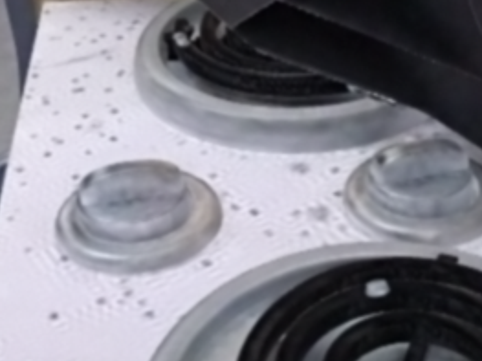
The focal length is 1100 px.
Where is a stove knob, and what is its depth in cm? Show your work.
Location: (131, 215)
Edge pixels: (77, 200), (188, 200)
Span in pixels = 188 - 77 = 111 px
True span ≈ 3.5 cm
Depth = focal length * true span / span in pixels = 1100 * 3.5 / 111 = 34.7 cm
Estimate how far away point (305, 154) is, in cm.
40.1
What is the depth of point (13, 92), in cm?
164.2
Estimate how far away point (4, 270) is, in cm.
34.3
